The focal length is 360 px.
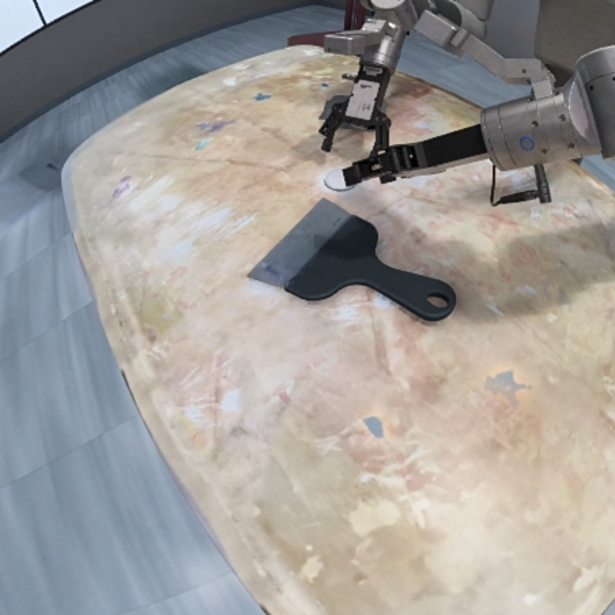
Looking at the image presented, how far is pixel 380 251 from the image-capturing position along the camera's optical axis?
0.451m

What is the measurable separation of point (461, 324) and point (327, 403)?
173mm

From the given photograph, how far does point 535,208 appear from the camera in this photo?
0.462 meters

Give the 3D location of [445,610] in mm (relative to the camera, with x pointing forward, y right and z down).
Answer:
(236, 127, 277)

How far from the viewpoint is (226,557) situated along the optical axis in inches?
11.30

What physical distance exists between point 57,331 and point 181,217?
123.6 centimetres

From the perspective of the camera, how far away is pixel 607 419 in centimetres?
29.8

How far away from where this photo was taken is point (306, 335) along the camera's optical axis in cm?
40.1

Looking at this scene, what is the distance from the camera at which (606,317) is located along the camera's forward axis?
0.359 metres

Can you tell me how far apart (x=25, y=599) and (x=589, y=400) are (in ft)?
5.614

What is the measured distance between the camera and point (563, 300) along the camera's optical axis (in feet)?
1.250

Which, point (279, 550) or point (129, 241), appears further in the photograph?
point (129, 241)

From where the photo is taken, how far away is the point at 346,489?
0.312 meters

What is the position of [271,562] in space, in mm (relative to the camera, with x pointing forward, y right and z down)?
(280, -32, 237)

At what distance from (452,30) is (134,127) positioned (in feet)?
2.541

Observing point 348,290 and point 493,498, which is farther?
point 348,290
